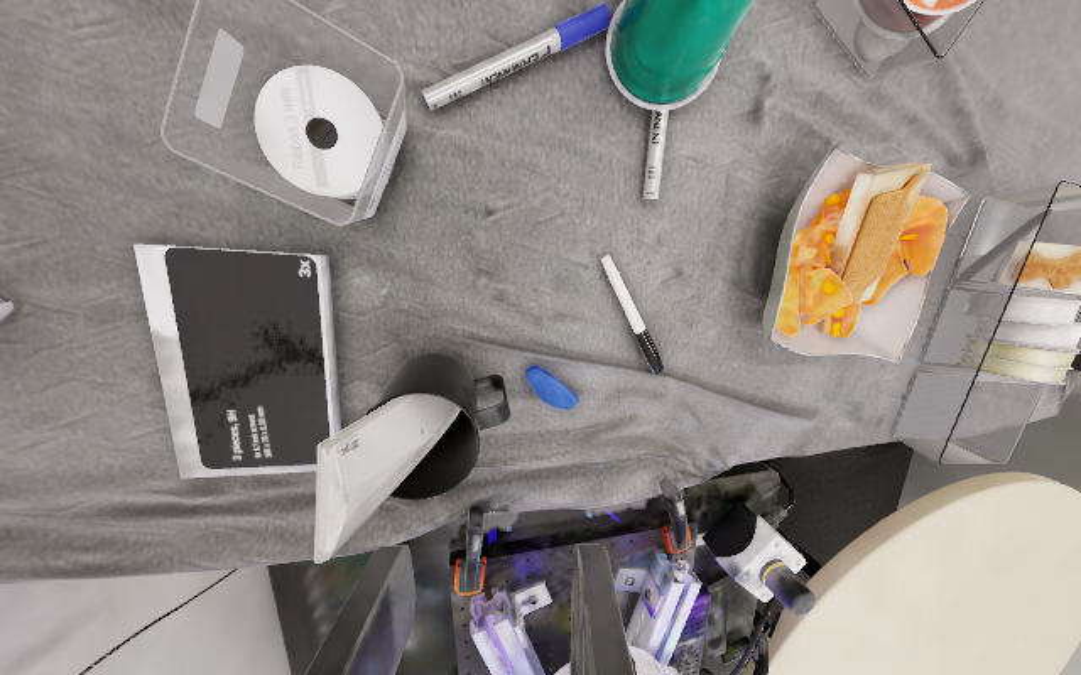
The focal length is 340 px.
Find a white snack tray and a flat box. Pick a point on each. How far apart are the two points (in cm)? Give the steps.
White snack tray: at (882, 328), depth ≈ 37.2 cm
Flat box: at (239, 351), depth ≈ 27.1 cm
Difference across the image ≈ 62.2 cm
Depth difference = 37.2 − 27.1 = 10.1 cm
Straight-line distance = √(difference across the image² + depth difference²) = √(62.2² + 10.1²) = 63.0 cm
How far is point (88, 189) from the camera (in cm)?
24.6
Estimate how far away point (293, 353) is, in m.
0.279
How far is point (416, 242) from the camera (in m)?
0.293
